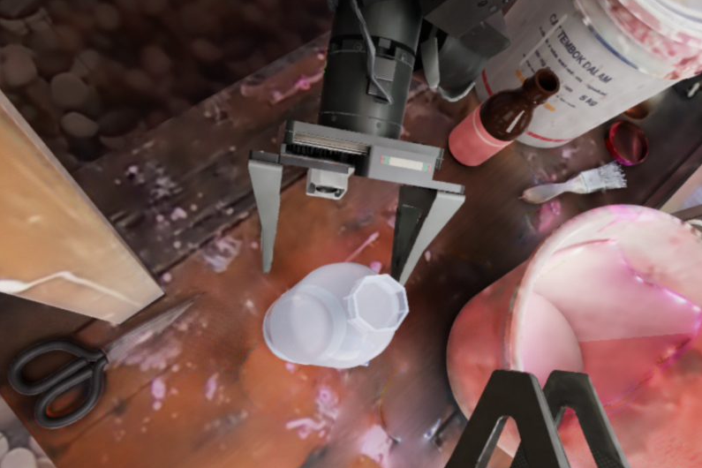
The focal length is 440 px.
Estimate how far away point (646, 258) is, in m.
0.375
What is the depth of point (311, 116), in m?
0.461
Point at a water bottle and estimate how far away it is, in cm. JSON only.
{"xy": [319, 317], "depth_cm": 22.2}
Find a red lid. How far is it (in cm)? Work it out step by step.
Pixel: (633, 148)
Endpoints: (609, 126), (643, 160)
Apparent size = sqrt((643 - 609)**2 + (160 - 126)**2) = 48 px
Real size ~ 6.1 cm
Distance = focal length * real size / apparent size = 440 * 6.1 / 48 = 55.9 cm
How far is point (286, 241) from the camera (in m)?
0.424
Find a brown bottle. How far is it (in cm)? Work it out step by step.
Pixel: (517, 111)
Endpoints: (452, 158), (556, 75)
Apparent size = sqrt((556 - 452)**2 + (158 - 75)**2) = 133 px
Real size ~ 12.9 cm
Distance = focal length * real size / apparent size = 440 * 12.9 / 133 = 42.7 cm
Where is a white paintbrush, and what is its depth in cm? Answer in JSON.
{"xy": [580, 179], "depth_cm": 51.9}
